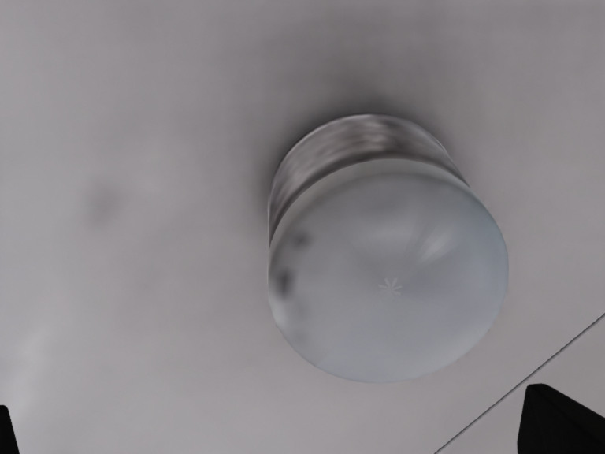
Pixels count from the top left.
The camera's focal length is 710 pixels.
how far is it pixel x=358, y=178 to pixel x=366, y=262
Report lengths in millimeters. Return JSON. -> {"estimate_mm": 21}
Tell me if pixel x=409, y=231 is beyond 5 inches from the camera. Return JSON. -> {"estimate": true}
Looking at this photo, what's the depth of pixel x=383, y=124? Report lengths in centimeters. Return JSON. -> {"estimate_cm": 19.8}
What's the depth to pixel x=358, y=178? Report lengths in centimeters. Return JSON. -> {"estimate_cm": 16.5}
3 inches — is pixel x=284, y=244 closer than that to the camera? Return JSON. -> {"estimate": false}
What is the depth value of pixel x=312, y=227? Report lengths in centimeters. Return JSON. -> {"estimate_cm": 16.8}
